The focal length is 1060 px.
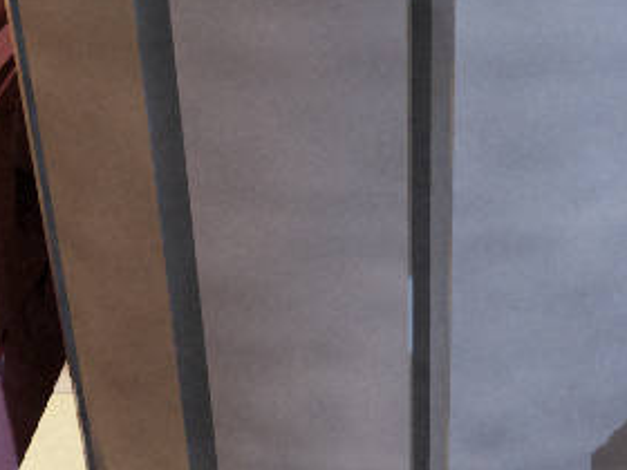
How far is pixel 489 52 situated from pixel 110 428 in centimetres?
3.1

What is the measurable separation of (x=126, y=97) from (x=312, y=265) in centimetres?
1.1

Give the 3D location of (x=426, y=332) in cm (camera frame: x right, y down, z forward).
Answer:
(0.6, 0.6, 6.0)

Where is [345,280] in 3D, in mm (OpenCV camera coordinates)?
(1, 2, 47)

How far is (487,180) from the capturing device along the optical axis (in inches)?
1.76

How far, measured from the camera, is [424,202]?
57 millimetres

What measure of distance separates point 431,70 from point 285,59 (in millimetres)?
12

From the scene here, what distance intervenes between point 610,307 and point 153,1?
0.025 metres

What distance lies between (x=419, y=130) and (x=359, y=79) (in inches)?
0.48

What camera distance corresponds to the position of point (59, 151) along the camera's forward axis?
55 millimetres

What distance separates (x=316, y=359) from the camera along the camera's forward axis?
4.9 centimetres

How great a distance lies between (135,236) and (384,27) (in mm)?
17

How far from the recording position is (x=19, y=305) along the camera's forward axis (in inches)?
2.58

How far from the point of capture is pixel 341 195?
0.046 metres

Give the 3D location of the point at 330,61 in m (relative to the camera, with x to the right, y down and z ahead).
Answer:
(0.001, -0.007, 0.044)

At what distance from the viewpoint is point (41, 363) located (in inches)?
2.70

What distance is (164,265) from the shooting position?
0.051m

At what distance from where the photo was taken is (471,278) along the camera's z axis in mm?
46
